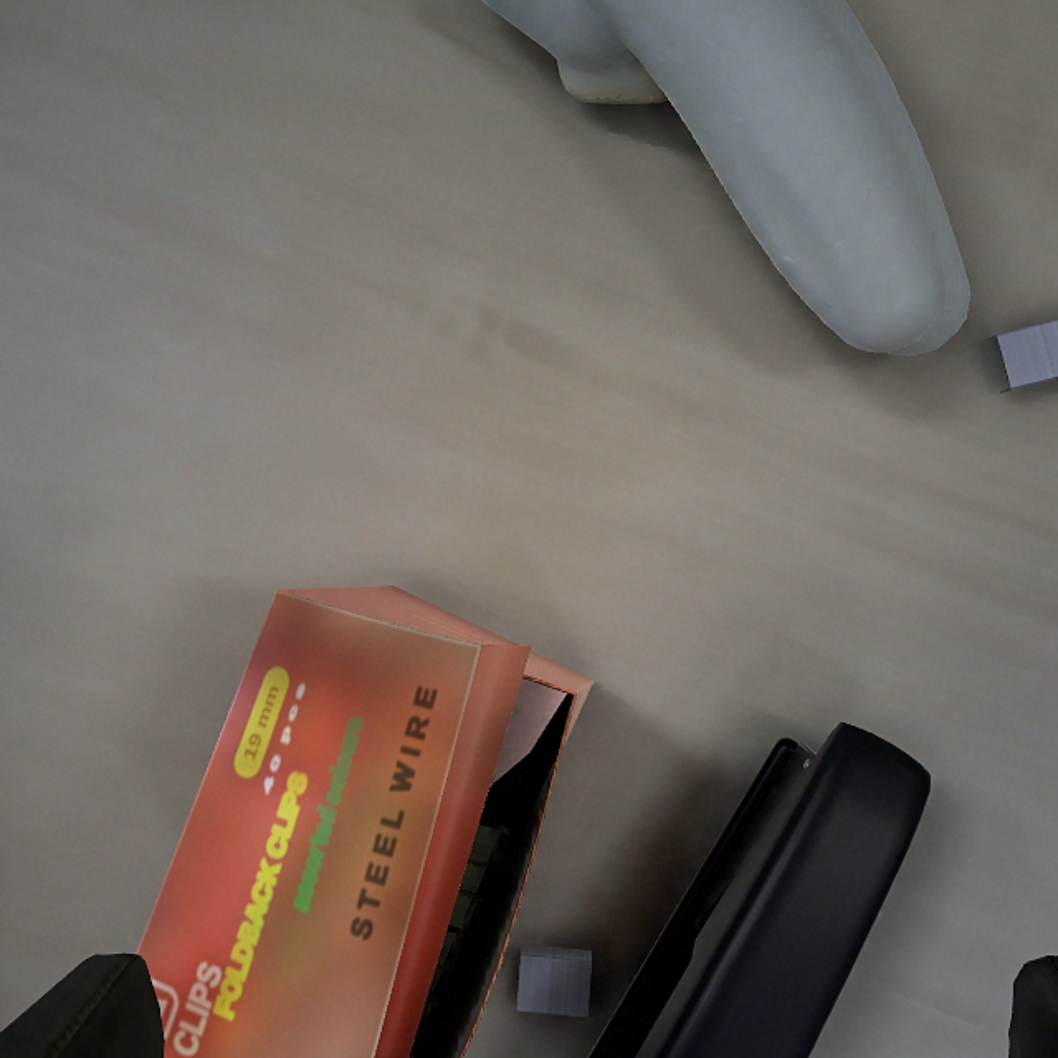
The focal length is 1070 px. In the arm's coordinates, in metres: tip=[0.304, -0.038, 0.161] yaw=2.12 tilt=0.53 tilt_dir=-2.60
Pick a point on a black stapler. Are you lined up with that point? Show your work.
Black stapler: pixel (822, 857)
Going straight down, the gripper lands at: (574, 727)
Gap right in the image ≈ 0.047 m
Gap up in the image ≈ -0.018 m
Image right, in the arm's axes = (cos(yaw), sin(yaw)) = (cos(2.12), sin(2.12)) = (-0.522, 0.853)
Image up, in the arm's axes = (-sin(yaw), cos(yaw)) = (-0.853, -0.522)
Move = gap right × image right + gap up × image up = 0.047 × (-0.522, 0.853) + (-0.018) × (-0.853, -0.522) = (-0.009, 0.049) m
Goal = tip + move = (0.304, -0.038) + (-0.009, 0.049) = (0.295, 0.011) m
Distance to move = √((-0.009)² + 0.049²) = 0.050 m
Lined up (within 0.02 m)? 0.050 ≥ 0.02, so no
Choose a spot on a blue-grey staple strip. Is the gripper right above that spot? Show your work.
Blue-grey staple strip: pixel (1017, 346)
Going straight down, the gripper lands at: (574, 727)
Gap right in the image ≈ 0.099 m
Gap up in the image ≈ 0.085 m
Image right, in the arm's axes = (cos(yaw), sin(yaw)) = (cos(2.12), sin(2.12)) = (-0.522, 0.853)
Image up, in the arm's axes = (-sin(yaw), cos(yaw)) = (-0.853, -0.522)
Move = gap right × image right + gap up × image up = 0.099 × (-0.522, 0.853) + 0.085 × (-0.853, -0.522) = (-0.124, 0.040) m
Goal = tip + move = (0.304, -0.038) + (-0.124, 0.040) = (0.180, 0.002) m
Distance to move = √((-0.124)² + 0.040²) = 0.130 m
Lined up (within 0.02 m)? 0.130 ≥ 0.02, so no
